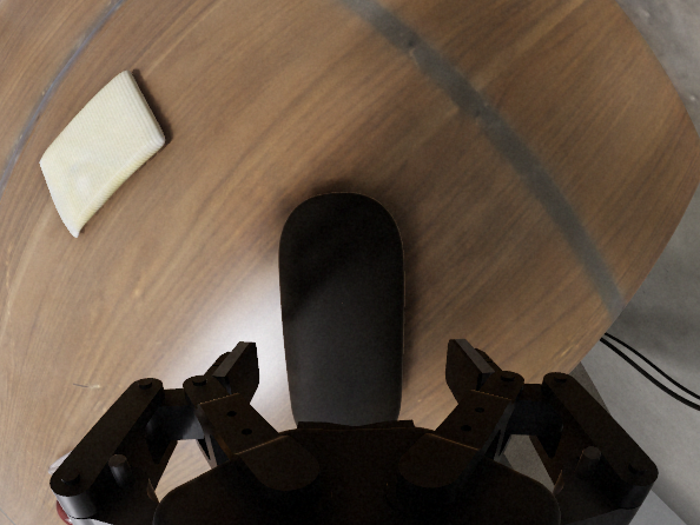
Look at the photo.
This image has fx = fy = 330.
What's the difference between how far the glasses case near <328, 340> is and how far the spot at pixel <268, 447> is from the camera? Report lengths in cm. No need to be exact. Format: JSON
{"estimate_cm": 11}
Camera distance of the spot at pixel <38, 186>? Report lengths in cm. No need to be exact. Format: JSON
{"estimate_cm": 19}
How much distance separates the camera from the yellow sponge near <87, 180>? Report lengths in cm. No need to be exact. Format: JSON
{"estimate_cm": 18}
